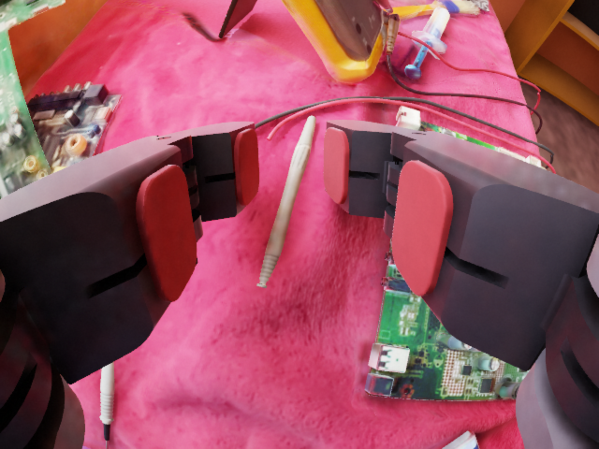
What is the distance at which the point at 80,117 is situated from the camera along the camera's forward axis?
0.204 m

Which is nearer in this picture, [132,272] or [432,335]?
[132,272]

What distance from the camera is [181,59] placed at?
0.747 feet

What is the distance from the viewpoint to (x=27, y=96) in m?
0.220

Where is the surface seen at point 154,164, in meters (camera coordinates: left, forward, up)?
(0.036, 0.069, 0.015)

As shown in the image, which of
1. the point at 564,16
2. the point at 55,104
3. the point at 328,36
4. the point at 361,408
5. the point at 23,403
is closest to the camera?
the point at 23,403

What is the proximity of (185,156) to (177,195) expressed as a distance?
0.030m

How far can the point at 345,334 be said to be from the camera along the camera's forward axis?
159 mm

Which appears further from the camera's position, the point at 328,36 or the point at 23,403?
the point at 328,36

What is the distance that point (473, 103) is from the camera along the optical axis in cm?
22.6

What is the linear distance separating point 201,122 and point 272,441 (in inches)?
8.31

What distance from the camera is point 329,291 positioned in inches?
6.51

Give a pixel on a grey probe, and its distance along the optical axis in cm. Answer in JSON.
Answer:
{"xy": [268, 265], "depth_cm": 16.4}

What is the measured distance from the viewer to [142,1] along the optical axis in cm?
26.6

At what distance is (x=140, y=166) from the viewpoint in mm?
64

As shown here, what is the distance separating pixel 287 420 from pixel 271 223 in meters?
0.112

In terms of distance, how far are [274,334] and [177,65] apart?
0.232 metres

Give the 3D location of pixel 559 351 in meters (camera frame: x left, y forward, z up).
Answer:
(-0.046, 0.036, -0.022)
